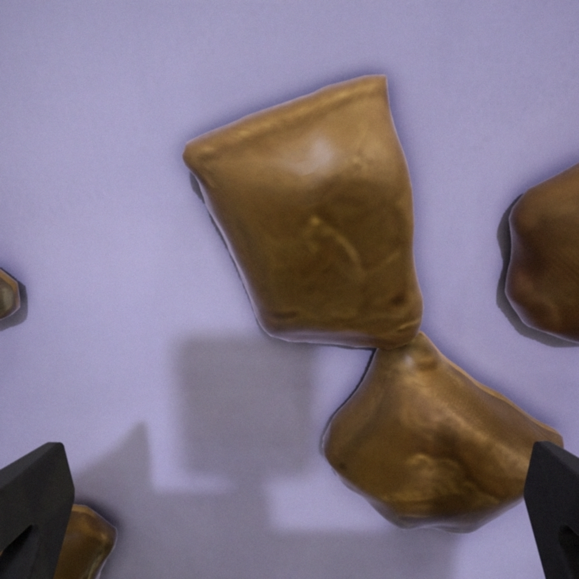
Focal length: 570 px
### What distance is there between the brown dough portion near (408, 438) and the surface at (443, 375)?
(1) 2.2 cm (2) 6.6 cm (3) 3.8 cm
1

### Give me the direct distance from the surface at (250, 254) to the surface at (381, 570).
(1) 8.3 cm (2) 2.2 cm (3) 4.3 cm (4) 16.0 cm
4

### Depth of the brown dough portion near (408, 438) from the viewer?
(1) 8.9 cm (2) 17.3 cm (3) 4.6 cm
2

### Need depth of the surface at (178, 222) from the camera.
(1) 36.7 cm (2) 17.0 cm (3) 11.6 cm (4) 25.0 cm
2

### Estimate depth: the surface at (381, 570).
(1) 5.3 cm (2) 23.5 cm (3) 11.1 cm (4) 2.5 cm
2

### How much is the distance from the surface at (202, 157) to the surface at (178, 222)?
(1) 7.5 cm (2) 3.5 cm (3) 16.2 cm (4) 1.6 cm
2

